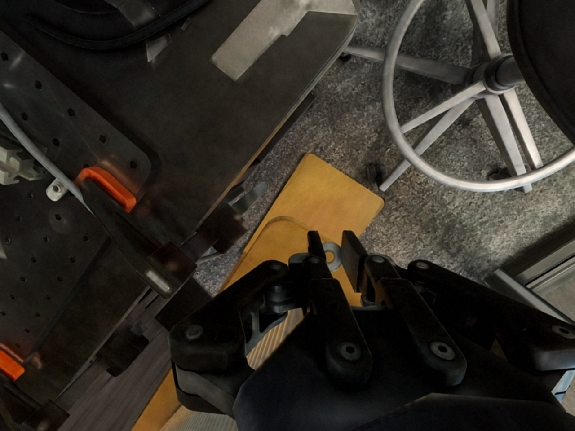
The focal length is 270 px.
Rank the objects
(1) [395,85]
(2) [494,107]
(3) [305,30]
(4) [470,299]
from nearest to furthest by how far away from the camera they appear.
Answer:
(4) [470,299], (3) [305,30], (2) [494,107], (1) [395,85]

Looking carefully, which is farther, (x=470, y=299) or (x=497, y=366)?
(x=470, y=299)

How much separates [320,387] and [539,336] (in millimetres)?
73

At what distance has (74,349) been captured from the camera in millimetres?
263

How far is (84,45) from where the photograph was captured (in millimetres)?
169

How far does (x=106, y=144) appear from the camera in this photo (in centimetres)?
18.0

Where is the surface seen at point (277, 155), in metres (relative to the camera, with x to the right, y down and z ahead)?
(-0.033, -0.207, 0.921)

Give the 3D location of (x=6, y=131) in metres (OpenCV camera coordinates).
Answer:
(-0.189, -0.056, 0.180)

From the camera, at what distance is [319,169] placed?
901mm

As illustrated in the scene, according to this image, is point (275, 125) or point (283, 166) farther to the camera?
point (283, 166)

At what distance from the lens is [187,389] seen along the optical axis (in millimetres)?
82

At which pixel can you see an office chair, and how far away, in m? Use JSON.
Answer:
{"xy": [546, 52], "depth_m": 0.167}

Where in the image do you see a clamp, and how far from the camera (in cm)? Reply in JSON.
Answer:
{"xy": [225, 228], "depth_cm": 24.9}

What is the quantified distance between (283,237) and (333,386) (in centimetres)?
20.5

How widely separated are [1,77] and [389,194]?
91.8 cm

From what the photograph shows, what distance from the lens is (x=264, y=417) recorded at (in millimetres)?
61

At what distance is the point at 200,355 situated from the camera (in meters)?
0.077

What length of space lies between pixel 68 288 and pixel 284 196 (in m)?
0.749

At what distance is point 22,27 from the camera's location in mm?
176
